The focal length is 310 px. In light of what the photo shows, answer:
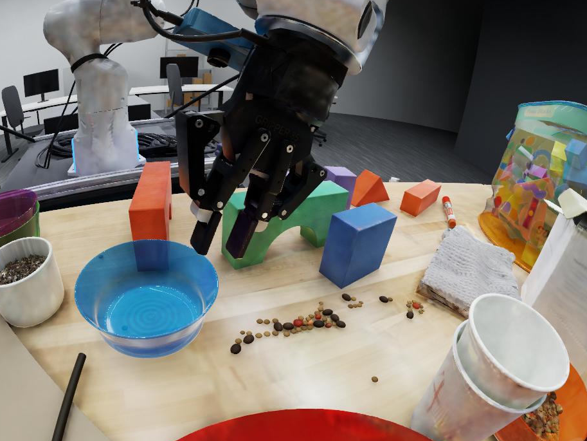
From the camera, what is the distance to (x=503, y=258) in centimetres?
38.9

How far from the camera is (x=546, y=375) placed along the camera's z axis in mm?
132

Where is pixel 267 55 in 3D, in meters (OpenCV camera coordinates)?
(-0.015, -0.111, 0.187)

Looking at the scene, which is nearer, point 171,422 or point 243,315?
point 171,422

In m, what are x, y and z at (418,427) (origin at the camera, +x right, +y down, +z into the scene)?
(0.094, 0.145, 0.175)

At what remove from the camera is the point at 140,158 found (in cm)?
65.4

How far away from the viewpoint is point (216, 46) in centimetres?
23.5

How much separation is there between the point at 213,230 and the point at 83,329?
153 millimetres

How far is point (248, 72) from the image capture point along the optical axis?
0.19 meters

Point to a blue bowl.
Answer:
(131,313)

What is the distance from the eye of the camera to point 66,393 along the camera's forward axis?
146 mm

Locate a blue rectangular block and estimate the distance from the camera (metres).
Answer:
(365, 250), 0.320 metres

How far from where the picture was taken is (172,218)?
0.41 m

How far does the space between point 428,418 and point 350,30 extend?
0.808 feet

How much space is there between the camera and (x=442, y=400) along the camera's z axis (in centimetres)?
15.5

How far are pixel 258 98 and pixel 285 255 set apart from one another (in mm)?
213

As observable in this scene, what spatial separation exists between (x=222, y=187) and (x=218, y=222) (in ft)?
0.09

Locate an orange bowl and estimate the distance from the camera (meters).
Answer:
[573, 391], 0.174 meters

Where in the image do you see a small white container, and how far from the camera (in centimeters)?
[18,303], 18.2 centimeters

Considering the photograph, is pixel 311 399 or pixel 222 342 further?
pixel 222 342

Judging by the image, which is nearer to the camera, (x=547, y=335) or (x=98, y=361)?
(x=547, y=335)
